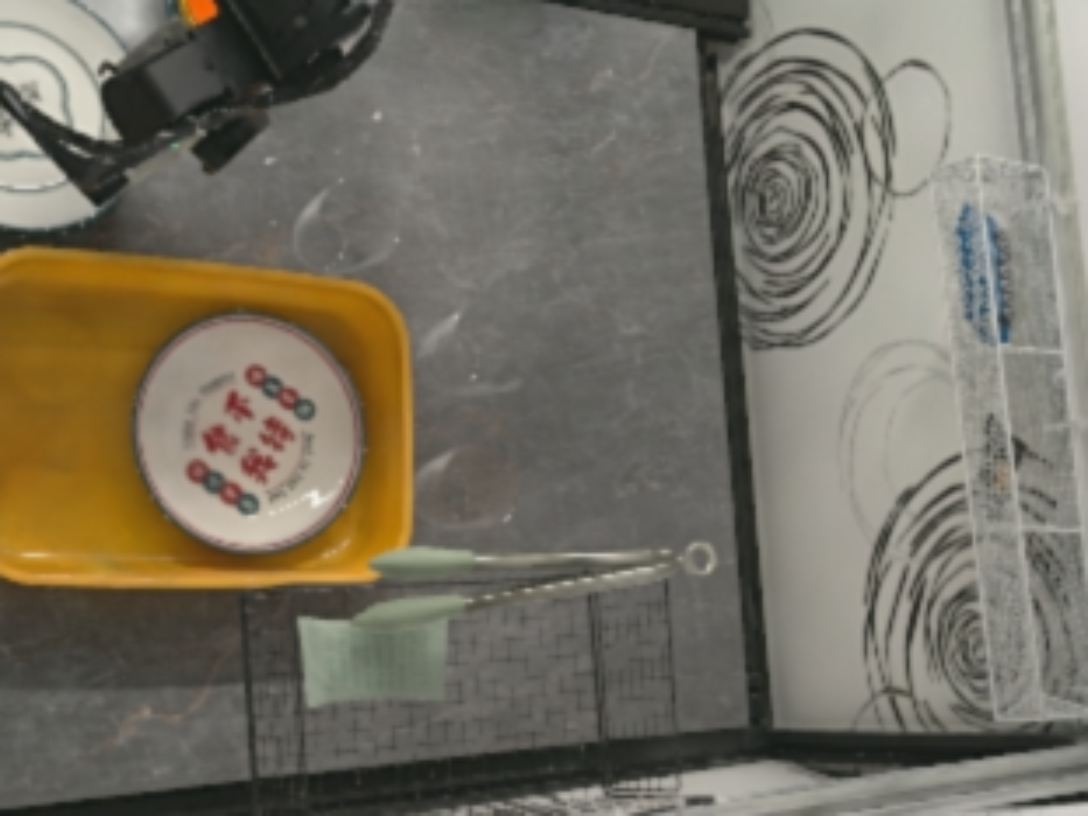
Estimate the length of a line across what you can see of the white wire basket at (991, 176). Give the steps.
True size ≈ 46.2 cm
Opposite edges: (1000, 157), (1065, 717)
Size in the image = sqrt((1065 - 1000)^2 + (717 - 157)^2) = 564 px
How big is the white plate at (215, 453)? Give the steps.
True size ≈ 19.9 cm
Opposite edges: (250, 311), (250, 555)
Size in the image = 555 - 311 = 244 px
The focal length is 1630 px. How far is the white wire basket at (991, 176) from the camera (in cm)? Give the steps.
Depth = focal length * true size / size in the image = 1630 * 46.2 / 564 = 133.5 cm
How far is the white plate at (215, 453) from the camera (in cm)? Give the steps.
Depth = focal length * true size / size in the image = 1630 * 19.9 / 244 = 132.9 cm
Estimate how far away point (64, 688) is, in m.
1.233
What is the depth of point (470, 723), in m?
1.418
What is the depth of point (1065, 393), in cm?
132.2
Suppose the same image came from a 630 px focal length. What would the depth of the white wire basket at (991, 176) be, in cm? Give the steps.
Depth = focal length * true size / size in the image = 630 * 46.2 / 564 = 51.6 cm
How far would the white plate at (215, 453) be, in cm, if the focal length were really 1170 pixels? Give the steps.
Depth = focal length * true size / size in the image = 1170 * 19.9 / 244 = 95.4 cm
